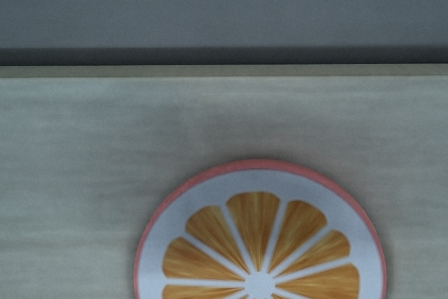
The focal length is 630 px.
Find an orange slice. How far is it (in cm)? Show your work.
Location: (194, 271)
Edge pixels: (136, 255), (383, 255)
Apparent span = 383 - 136 = 247 px
True span ≈ 5.6 cm
Depth = focal length · true span / apparent span = 630 · 5.6 / 247 = 14.3 cm
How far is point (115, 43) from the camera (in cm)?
15.3
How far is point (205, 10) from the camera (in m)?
0.15
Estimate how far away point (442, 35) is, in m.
0.15
